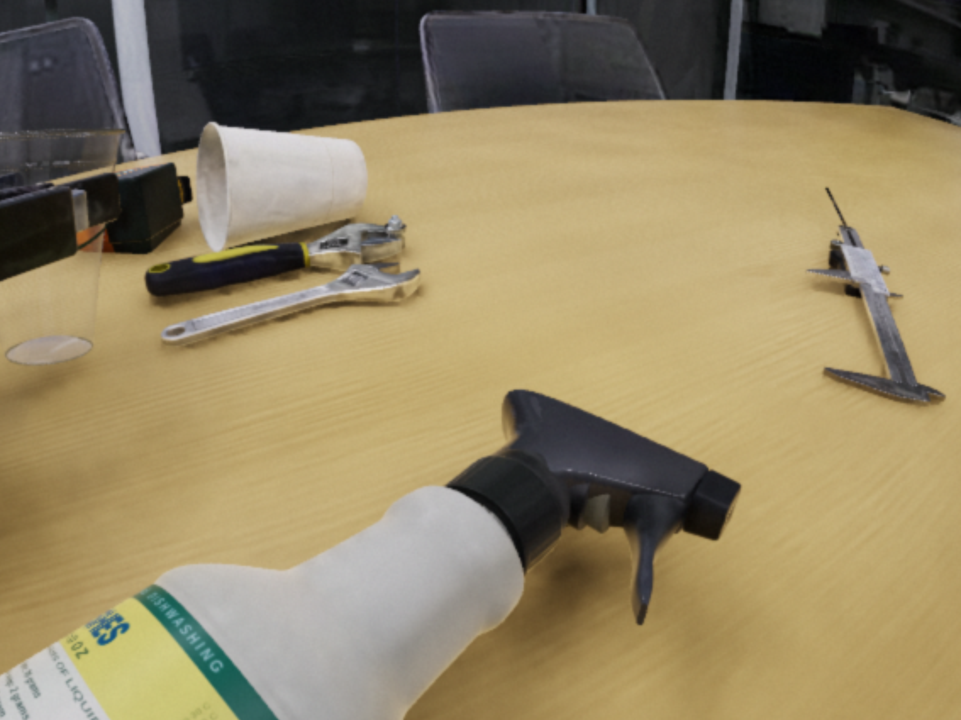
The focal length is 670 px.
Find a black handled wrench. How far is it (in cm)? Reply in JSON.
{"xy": [263, 260], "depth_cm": 39.5}
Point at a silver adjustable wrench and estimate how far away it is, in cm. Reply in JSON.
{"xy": [365, 288], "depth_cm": 36.6}
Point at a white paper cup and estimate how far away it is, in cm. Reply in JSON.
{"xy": [231, 197], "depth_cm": 40.7}
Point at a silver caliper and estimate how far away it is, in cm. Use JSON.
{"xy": [855, 278], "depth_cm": 37.3}
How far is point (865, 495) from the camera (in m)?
0.224
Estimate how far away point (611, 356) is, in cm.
31.8
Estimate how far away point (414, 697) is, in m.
0.131
